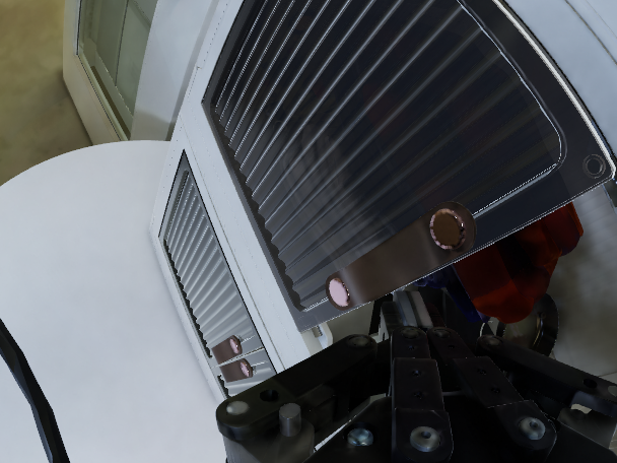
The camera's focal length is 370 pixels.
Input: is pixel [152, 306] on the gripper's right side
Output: no
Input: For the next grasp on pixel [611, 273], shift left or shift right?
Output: Hmm, right.
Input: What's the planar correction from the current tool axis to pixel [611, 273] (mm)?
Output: Go 257 mm right and 30 mm down.
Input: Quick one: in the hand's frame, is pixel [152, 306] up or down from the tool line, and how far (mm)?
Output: Shift 139 mm down.
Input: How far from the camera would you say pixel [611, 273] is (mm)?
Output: 291 mm or so.
